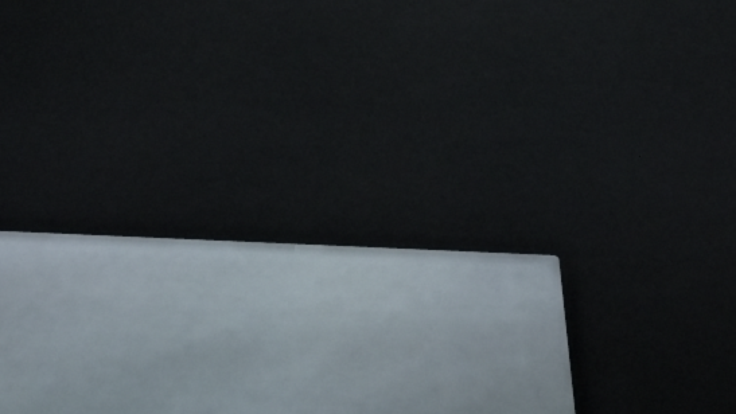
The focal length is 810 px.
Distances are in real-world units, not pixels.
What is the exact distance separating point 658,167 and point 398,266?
0.058 meters

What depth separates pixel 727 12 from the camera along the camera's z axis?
7.32 inches

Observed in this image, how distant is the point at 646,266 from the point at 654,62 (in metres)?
0.056

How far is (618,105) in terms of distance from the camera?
166mm

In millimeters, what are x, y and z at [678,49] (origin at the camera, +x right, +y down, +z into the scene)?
(67, -34, 177)

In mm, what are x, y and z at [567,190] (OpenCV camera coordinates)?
(37, -3, 150)

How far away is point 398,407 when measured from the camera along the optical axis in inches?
4.48

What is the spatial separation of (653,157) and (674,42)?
37 mm

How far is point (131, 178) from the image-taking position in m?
0.152

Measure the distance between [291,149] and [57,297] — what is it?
0.172 feet

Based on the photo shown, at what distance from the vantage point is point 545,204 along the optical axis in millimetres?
148

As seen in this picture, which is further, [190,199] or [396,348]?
[190,199]

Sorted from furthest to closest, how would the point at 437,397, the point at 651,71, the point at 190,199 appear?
the point at 651,71 → the point at 190,199 → the point at 437,397

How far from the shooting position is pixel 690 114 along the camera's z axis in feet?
0.537

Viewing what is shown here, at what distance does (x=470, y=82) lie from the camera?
0.170 meters

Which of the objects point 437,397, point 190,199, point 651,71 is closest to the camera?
point 437,397

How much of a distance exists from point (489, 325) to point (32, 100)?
0.105 meters

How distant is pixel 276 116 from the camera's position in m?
0.164

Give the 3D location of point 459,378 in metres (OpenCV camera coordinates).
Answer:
(0.013, 0.025, 0.117)

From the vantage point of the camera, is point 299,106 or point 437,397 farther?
point 299,106

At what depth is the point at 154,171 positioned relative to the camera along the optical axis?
0.154 meters

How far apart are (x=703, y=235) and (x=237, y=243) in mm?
81

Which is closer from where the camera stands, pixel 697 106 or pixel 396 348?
pixel 396 348
